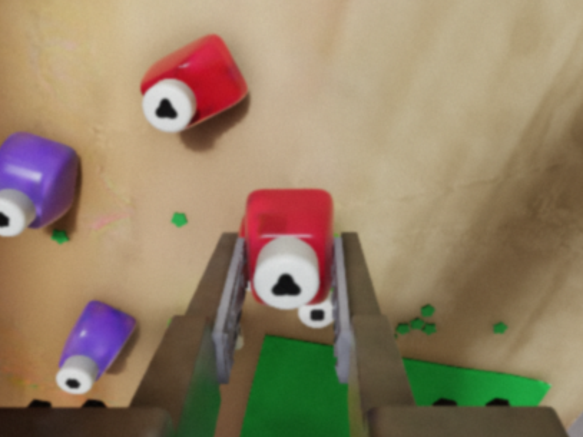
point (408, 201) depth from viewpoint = 0.20 meters
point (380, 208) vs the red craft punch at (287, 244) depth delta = 0.09 meters
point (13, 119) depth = 0.19 meters
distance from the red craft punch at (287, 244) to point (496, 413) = 0.06 meters
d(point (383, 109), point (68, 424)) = 0.15 meters
